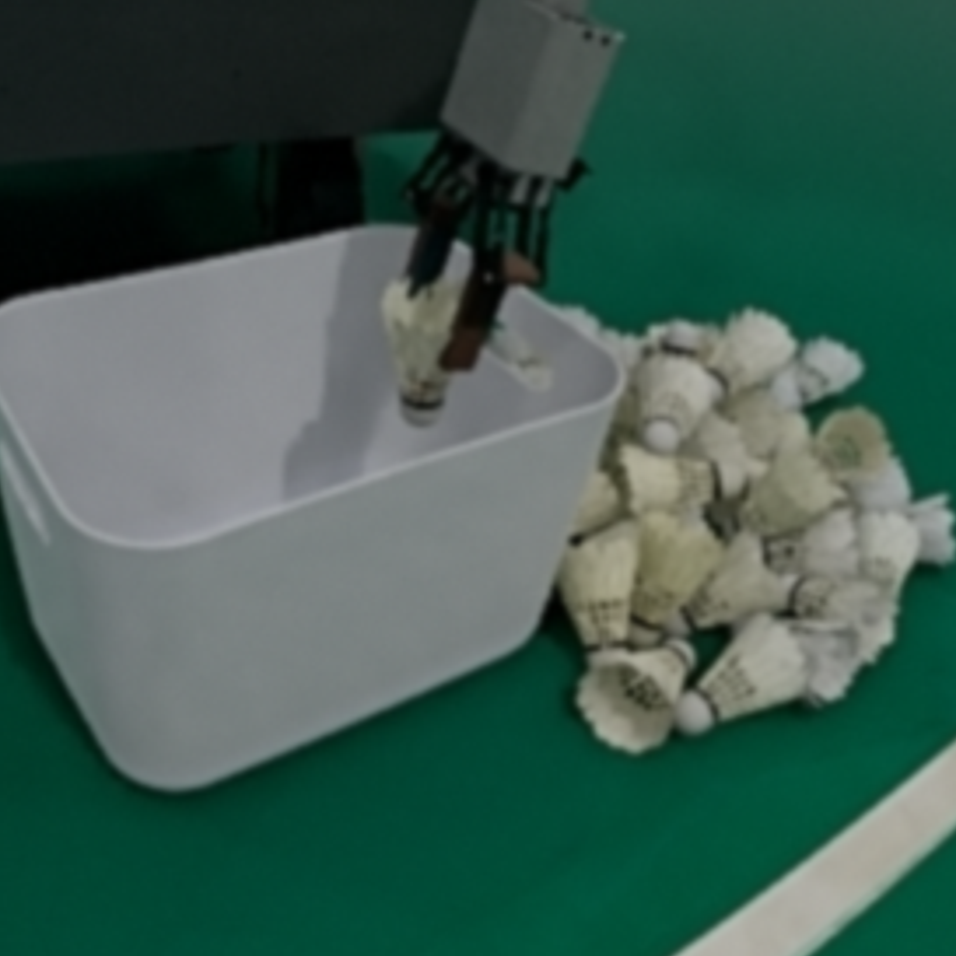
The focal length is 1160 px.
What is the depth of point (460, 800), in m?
0.606
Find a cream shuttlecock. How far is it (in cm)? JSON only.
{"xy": [670, 548], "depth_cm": 69.8}
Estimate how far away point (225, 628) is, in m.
0.516
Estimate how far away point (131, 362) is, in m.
0.679
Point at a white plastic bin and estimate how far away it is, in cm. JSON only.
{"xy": [197, 604], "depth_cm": 49.5}
